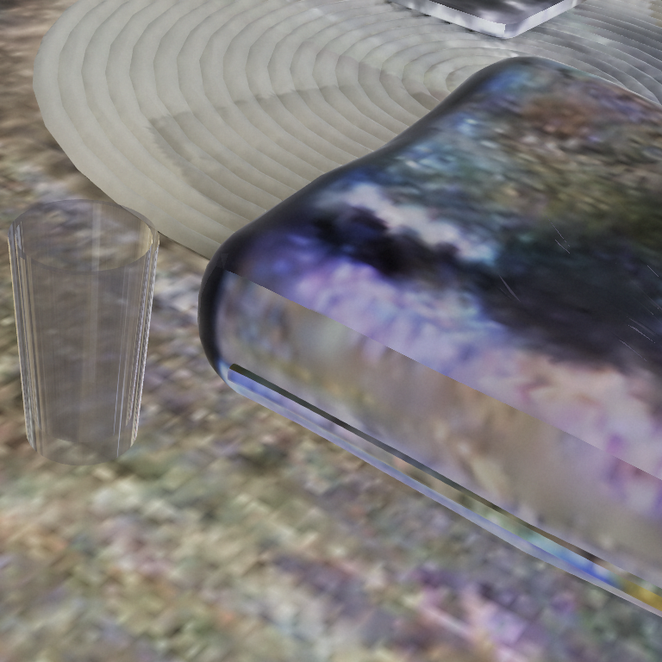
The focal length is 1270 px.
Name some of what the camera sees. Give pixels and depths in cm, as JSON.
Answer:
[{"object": "small clear cup", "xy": [87, 401], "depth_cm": 28.0}]

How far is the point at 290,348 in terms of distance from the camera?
281mm

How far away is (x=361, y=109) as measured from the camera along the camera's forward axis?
467 millimetres

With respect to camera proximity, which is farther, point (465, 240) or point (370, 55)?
point (370, 55)

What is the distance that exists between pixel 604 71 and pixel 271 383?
295 millimetres

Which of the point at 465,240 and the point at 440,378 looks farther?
the point at 465,240

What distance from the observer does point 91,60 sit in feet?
1.554

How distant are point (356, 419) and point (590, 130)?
0.128m

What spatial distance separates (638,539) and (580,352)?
4.1 cm

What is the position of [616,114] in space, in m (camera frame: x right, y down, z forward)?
(0.082, -0.062, 0.364)

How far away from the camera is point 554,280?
293 millimetres

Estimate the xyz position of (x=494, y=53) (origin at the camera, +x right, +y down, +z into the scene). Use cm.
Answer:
(6.8, -11.6, 52.8)

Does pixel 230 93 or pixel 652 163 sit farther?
pixel 230 93

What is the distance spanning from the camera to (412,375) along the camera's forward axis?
269 mm

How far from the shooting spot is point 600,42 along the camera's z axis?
1.821 feet

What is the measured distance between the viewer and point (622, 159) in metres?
0.346

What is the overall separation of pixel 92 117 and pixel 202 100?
4.2 cm

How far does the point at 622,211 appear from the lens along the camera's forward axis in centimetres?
32.0
